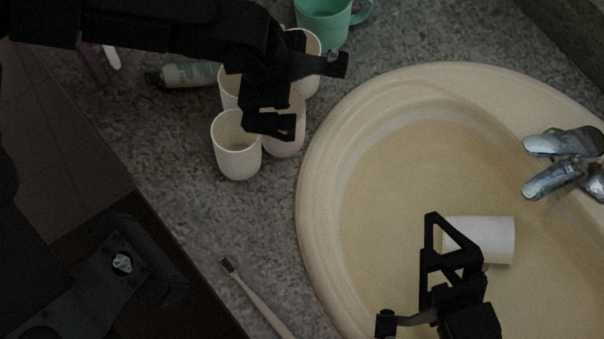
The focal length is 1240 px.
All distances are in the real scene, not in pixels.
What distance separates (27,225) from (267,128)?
19.79 inches

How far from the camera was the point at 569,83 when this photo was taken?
171.7 cm

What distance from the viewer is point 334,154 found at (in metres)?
1.672

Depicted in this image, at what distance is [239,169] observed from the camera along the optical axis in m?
1.620

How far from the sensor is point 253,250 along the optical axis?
1.614 metres

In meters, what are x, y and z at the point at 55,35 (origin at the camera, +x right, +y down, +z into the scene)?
(-0.280, -0.152, 1.401)

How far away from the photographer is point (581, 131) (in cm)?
157.3

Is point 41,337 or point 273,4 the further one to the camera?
point 273,4

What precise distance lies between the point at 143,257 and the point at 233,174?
64.4 cm

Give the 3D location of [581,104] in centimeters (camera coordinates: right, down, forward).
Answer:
(38.1, -8.9, 170.2)

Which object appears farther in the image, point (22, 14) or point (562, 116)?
point (562, 116)

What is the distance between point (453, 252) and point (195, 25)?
1.292 feet

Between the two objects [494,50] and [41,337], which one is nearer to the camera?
[41,337]

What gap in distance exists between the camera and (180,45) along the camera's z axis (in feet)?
4.738

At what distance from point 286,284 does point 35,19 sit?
47.0 centimetres

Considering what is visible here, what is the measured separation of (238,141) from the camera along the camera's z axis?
1.675 metres

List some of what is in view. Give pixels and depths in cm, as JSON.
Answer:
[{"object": "silver tap handle", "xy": [596, 146], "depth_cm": 156.8}, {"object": "mint green mug", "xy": [327, 0], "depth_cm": 174.5}, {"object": "white cup", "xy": [232, 149], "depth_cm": 167.7}, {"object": "white toothbrush", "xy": [265, 313], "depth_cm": 156.7}]

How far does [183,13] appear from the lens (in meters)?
1.406
